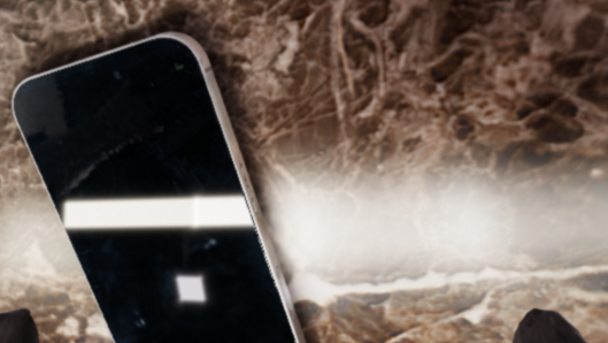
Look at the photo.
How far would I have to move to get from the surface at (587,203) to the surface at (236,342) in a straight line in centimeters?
13

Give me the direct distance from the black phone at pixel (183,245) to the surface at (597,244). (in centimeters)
13

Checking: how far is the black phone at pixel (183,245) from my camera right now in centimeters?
21

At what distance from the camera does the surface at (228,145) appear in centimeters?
20

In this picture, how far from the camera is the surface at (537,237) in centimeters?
20

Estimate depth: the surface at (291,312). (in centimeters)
22

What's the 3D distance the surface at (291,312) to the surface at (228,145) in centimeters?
6

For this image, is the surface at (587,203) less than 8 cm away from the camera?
no

